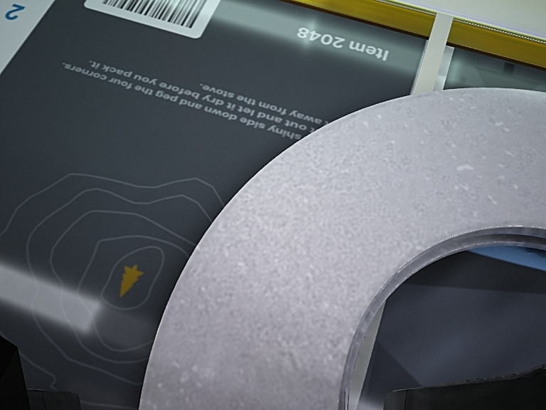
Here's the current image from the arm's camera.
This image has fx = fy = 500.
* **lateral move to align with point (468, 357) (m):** right 0.07
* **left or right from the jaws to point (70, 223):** left
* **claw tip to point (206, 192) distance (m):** 0.07
